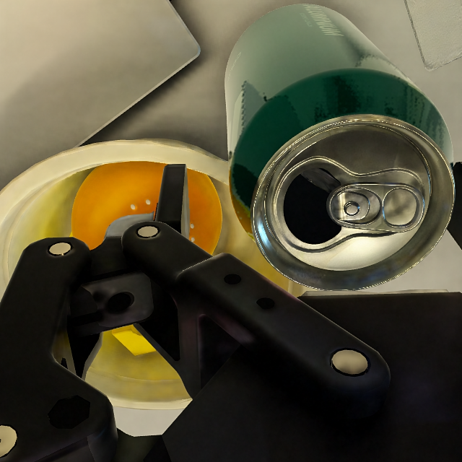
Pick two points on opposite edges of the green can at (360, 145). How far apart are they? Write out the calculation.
True size ≈ 6.0 cm
Endpoints: (228, 151), (451, 141)
Size in the image = √((451 - 228)² + (151 - 141)²) = 223 px
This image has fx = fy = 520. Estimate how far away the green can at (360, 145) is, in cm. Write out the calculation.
Depth = focal length × true size / size in the image = 520 × 6.0 / 223 = 14.0 cm
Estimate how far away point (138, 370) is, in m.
0.28
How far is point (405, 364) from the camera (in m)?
0.09
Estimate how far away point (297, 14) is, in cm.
19.6
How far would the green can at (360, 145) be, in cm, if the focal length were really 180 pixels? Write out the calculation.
Depth = focal length × true size / size in the image = 180 × 6.0 / 223 = 4.8 cm
